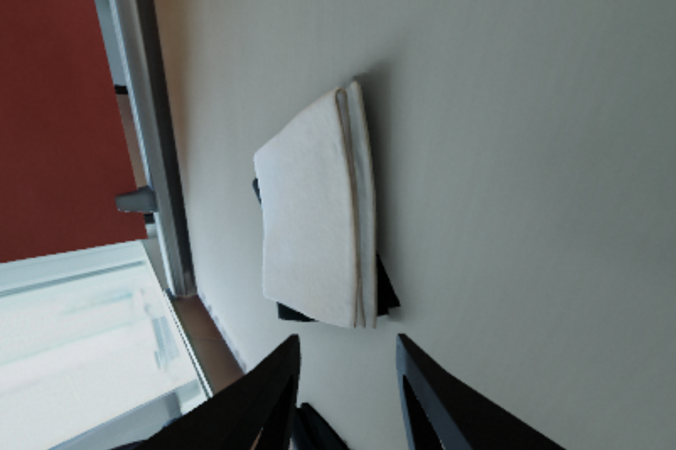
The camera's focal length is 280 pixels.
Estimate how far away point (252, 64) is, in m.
0.28
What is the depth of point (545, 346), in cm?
13.3
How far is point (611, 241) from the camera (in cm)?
10.8
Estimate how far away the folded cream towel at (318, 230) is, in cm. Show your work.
Physical size: about 16.3 cm
Edge pixels: (310, 104), (324, 321)
Size in pixels = sqrt((324 - 310)^2 + (321 - 104)^2) = 217 px
Distance = focal length * physical size / size in pixels = 280 * 16.3 / 217 = 21.0 cm
